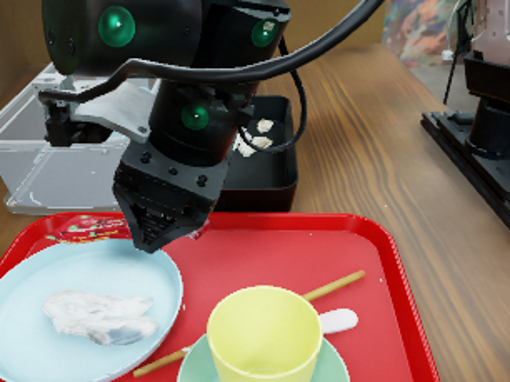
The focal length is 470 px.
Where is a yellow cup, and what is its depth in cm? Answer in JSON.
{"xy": [247, 326], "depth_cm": 35.5}
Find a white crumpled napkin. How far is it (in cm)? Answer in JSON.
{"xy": [127, 327], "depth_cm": 40.5}
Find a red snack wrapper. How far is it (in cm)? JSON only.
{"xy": [92, 227], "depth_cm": 39.4}
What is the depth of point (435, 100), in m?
0.797
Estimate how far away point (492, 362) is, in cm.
38.5
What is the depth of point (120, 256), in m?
0.501
